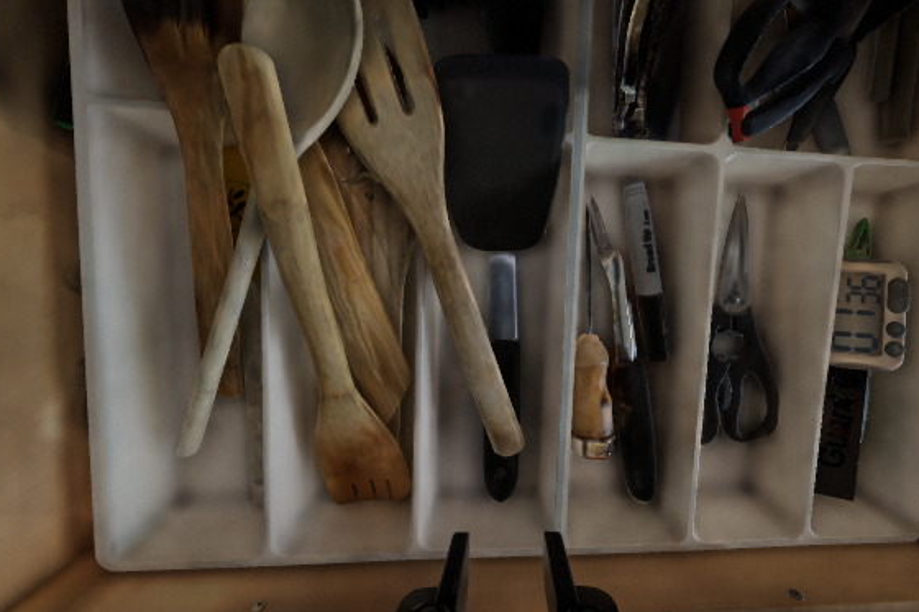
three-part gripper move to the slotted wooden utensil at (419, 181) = 5.0 centimetres left, 17.6 centimetres up, 2.2 centimetres forward
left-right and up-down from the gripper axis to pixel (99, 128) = 23.5 centimetres left, 20.8 centimetres up
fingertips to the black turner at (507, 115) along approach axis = 2.2 centimetres
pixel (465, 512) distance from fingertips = 12.7 centimetres
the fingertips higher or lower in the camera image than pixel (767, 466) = lower
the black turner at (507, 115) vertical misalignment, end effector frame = 21.7 centimetres up
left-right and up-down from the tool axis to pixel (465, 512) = 3.2 centimetres left, 4.2 centimetres down
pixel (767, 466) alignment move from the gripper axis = 21.1 centimetres right, 1.6 centimetres down
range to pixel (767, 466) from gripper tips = 25.0 centimetres
